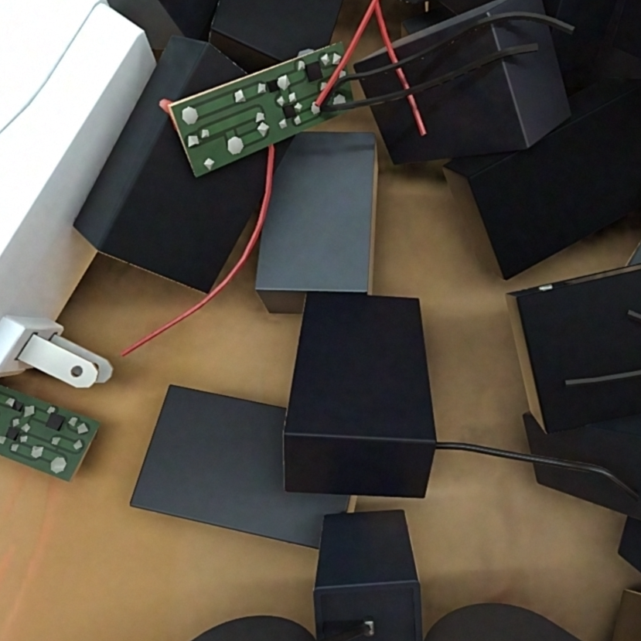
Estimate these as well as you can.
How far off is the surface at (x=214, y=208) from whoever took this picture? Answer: I'd say 5.2 in.
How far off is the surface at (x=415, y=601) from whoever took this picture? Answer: I'd say 3.5 in.
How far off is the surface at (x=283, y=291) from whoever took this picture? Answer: I'd say 5.6 in.
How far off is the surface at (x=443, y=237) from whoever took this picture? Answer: I'd say 6.3 in.
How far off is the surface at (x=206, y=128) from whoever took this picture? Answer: I'd say 4.7 in.
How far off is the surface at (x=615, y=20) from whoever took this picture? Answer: I'd say 5.1 in.
